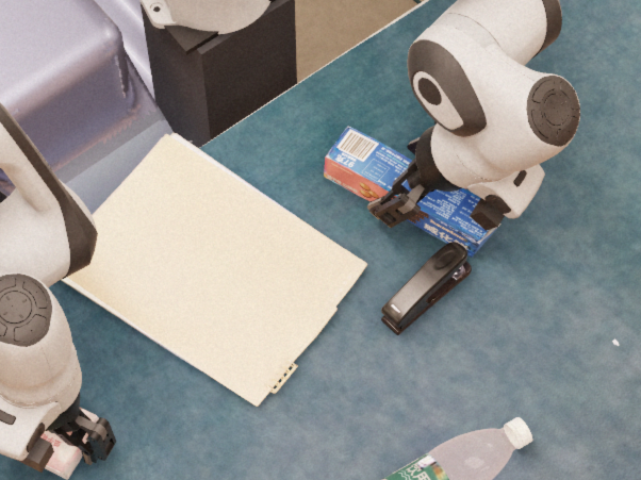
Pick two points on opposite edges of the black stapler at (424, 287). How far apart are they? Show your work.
Real size ~ 12.4 cm
Endpoints: (383, 323), (467, 251)
Apparent size = sqrt((467 - 383)**2 + (323 - 251)**2) = 111 px
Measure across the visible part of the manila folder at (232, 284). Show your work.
Real size ~ 29.7 cm
Endpoints: (107, 199), (312, 339)
Apparent size = sqrt((312 - 107)**2 + (339 - 199)**2) = 248 px
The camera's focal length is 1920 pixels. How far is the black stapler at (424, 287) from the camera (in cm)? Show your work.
Depth = focal length * real size / apparent size = 1920 * 12.4 / 111 = 214.5 cm
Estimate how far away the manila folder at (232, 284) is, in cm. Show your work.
Depth = focal length * real size / apparent size = 1920 * 29.7 / 248 = 229.9 cm
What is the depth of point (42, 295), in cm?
179.9
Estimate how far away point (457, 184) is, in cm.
203.8
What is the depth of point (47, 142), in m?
2.37
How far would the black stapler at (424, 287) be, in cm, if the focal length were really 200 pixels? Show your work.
Depth = focal length * real size / apparent size = 200 * 12.4 / 111 = 22.3 cm
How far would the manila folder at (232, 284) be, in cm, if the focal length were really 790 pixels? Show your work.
Depth = focal length * real size / apparent size = 790 * 29.7 / 248 = 94.6 cm
